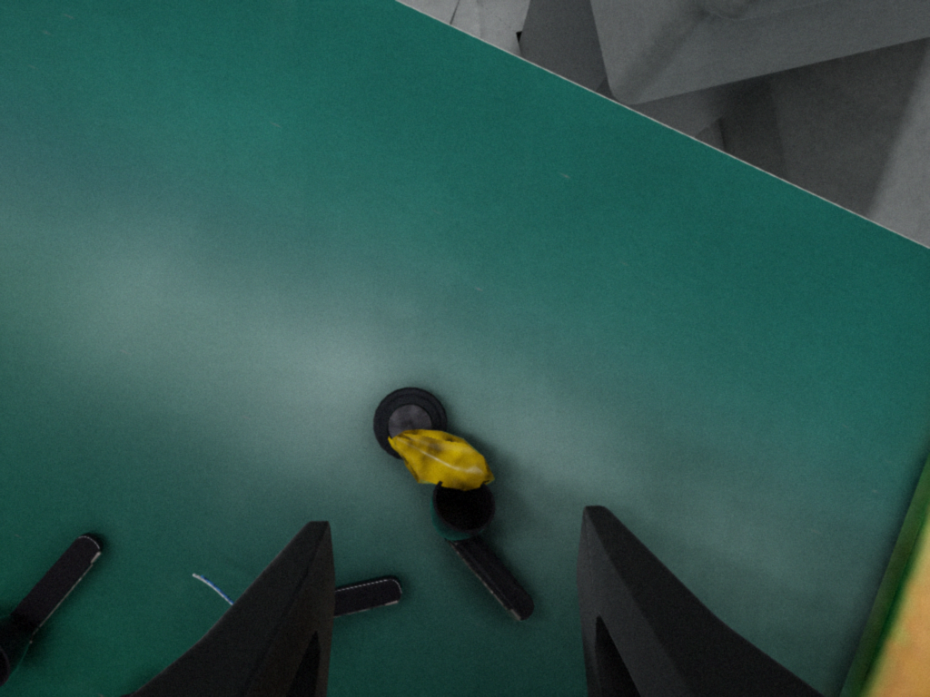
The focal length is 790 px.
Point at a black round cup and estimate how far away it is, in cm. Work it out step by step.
Pixel: (419, 426)
Edge pixels: (432, 523), (487, 486)
Span in the image = √((487 - 432)² + (523 - 486)²) = 66 px
True span ≈ 1.4 cm
Distance from the camera = focal length × true span / span in the image = 790 × 1.4 / 66 = 16.8 cm
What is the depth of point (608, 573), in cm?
9.3
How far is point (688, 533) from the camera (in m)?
0.176
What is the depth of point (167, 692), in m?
0.070
